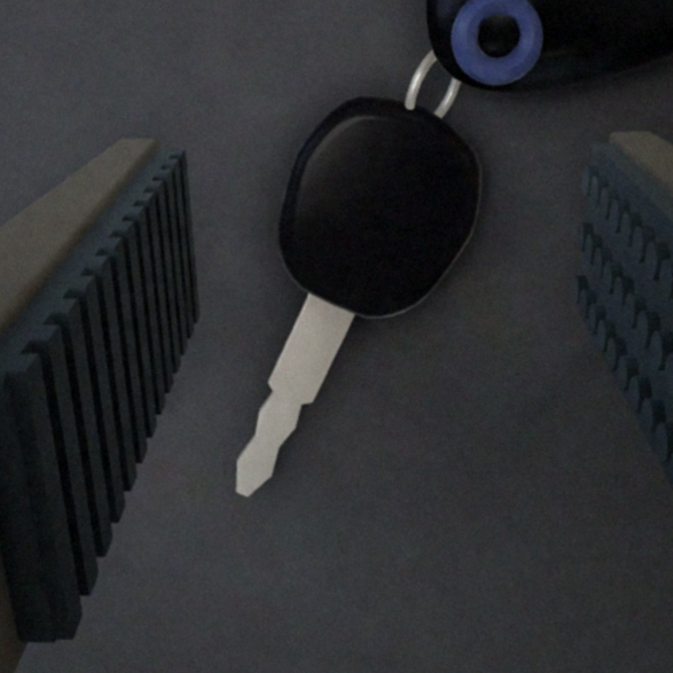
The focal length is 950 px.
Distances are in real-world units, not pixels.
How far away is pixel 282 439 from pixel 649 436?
79 mm

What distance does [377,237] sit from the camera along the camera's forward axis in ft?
0.45

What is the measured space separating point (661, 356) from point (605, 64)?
0.215 feet

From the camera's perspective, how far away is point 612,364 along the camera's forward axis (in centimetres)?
8.8

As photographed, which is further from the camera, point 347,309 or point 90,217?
point 347,309

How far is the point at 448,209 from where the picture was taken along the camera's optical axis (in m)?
0.14

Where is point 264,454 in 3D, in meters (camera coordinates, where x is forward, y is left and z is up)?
(0.149, 0.011, -0.018)

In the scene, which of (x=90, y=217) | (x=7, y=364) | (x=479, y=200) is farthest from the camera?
(x=479, y=200)

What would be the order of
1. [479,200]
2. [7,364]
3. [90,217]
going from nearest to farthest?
1. [7,364]
2. [90,217]
3. [479,200]

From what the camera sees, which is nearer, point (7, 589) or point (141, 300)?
point (7, 589)

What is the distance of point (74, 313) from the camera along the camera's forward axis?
0.06 metres

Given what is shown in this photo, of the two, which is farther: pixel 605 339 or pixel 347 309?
pixel 347 309

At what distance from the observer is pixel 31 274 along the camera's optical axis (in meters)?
0.06

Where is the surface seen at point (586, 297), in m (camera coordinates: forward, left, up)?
(0.098, -0.026, 0.004)

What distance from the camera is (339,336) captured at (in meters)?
0.14

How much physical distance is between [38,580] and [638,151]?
0.07m

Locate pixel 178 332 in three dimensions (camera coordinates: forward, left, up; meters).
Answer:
(0.097, 0.016, 0.000)

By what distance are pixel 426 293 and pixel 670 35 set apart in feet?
0.16

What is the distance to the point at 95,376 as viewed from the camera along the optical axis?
66mm

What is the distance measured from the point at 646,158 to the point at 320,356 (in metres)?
0.07

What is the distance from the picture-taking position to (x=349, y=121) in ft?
0.43

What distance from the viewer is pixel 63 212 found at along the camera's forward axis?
77mm
